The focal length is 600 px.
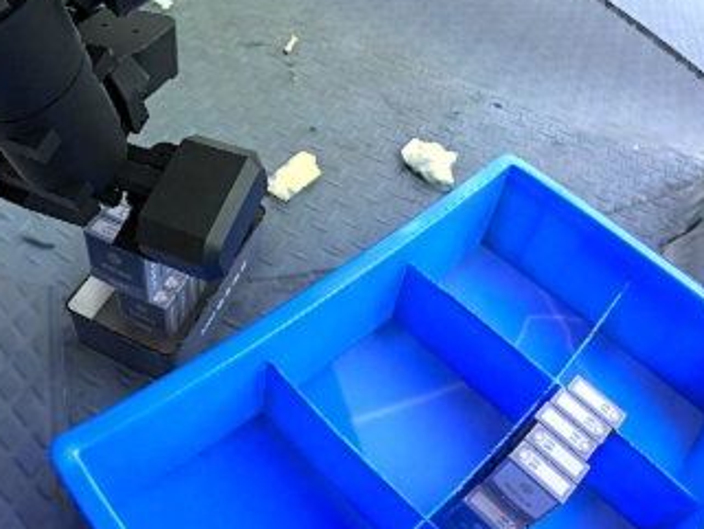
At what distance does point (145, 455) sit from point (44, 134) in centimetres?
22.6

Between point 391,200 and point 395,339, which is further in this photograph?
point 391,200

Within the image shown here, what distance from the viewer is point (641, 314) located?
1.615ft

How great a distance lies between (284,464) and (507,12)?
86.6cm

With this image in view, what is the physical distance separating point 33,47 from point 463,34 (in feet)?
2.698

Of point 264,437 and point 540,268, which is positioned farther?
point 540,268

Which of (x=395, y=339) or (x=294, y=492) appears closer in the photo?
(x=294, y=492)

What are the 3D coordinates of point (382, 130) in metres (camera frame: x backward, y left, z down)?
(-0.696, -0.037, -0.154)

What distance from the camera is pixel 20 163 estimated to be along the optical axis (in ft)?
0.751

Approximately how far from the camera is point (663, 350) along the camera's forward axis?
0.490m

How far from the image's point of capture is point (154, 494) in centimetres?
38.2

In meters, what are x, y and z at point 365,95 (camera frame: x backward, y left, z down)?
(-0.740, -0.019, -0.210)

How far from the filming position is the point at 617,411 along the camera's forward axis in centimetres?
37.2

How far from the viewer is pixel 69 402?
0.415 meters

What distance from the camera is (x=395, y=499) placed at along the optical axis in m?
0.349

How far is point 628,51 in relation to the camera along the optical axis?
3.104ft

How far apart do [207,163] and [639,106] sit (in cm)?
77.2

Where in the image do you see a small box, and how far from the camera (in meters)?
[534,486], 0.339 meters
